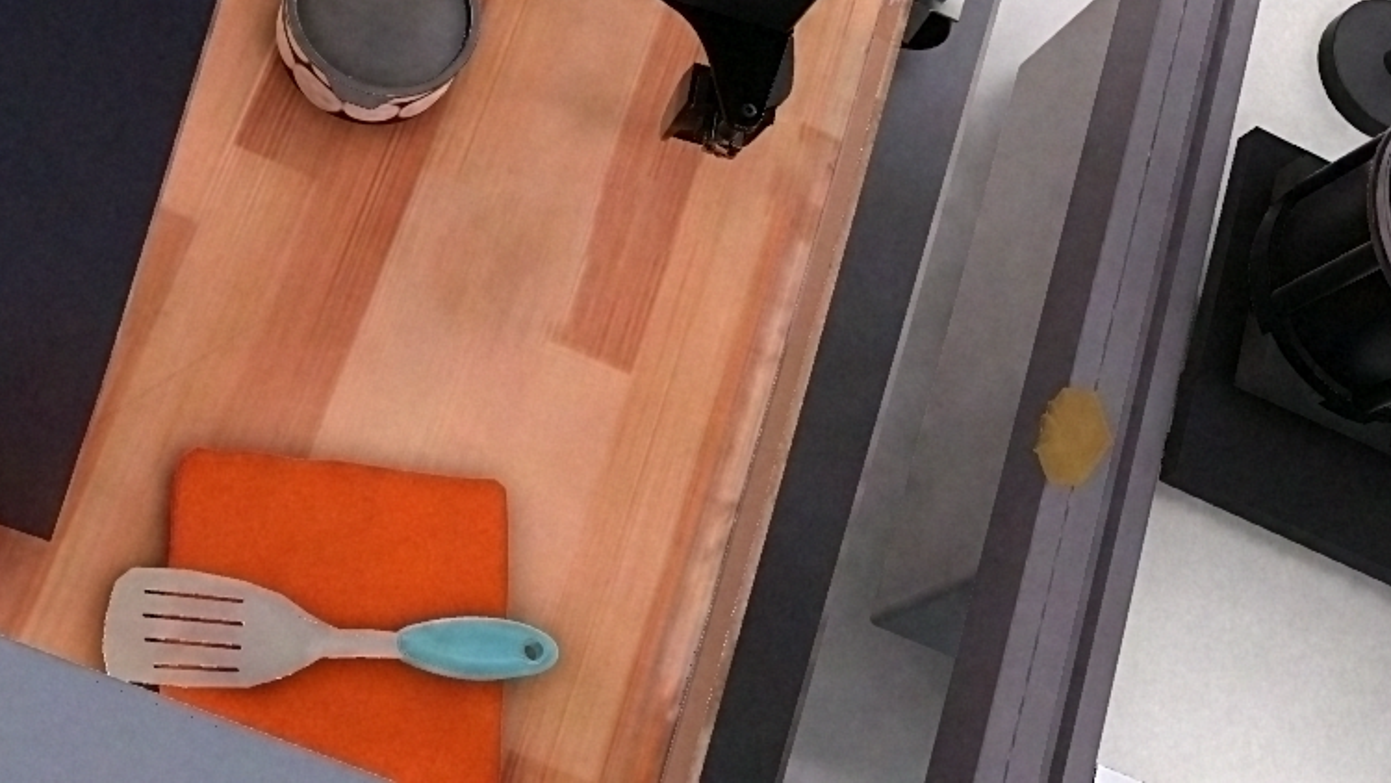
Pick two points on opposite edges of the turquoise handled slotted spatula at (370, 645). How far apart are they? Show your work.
Real size ≈ 13.8 cm
Edge pixels: (106, 621), (556, 662)
Size in pixels = √((556 − 106)² + (662 − 621)²) = 452 px
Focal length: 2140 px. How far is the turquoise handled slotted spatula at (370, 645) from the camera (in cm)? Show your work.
Distance from the camera = focal length × real size / size in pixels = 2140 × 13.8 / 452 = 65.3 cm
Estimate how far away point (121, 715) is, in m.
0.411
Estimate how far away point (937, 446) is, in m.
1.106
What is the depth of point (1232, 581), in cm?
77.1
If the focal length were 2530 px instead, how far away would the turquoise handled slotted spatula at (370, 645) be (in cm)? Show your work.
Distance from the camera = focal length × real size / size in pixels = 2530 × 13.8 / 452 = 77.2 cm
